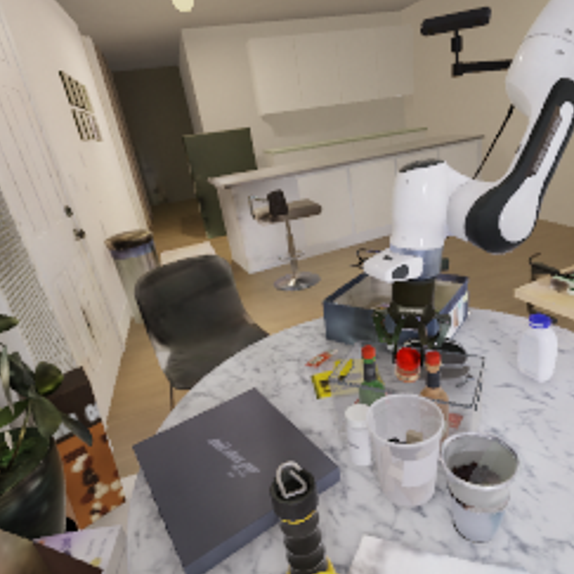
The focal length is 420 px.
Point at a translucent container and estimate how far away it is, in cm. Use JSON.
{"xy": [407, 466], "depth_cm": 59.6}
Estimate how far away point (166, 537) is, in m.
0.64
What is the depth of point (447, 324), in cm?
71.5
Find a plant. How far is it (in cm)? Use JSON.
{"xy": [27, 490], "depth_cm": 65.5}
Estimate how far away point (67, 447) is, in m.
0.80
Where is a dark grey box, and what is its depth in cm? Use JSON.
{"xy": [220, 449], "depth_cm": 76.3}
